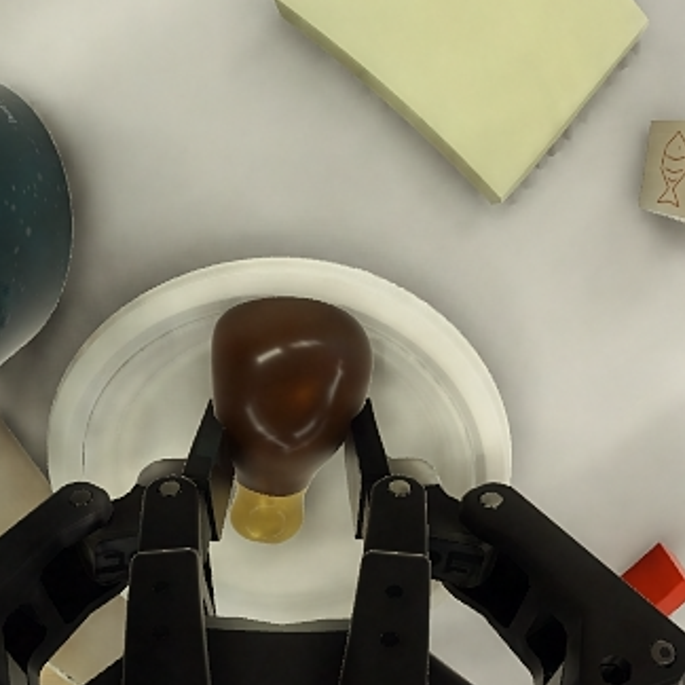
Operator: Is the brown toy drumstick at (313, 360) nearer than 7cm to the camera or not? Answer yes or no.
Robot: no
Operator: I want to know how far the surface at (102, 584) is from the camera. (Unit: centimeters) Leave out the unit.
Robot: 8.8
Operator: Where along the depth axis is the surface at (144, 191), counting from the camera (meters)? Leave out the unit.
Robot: 0.120
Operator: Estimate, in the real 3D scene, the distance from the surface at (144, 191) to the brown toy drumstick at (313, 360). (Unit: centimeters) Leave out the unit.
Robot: 6.8
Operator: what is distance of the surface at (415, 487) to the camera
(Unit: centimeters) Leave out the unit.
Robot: 9.5
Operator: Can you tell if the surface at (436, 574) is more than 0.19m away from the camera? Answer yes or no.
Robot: no
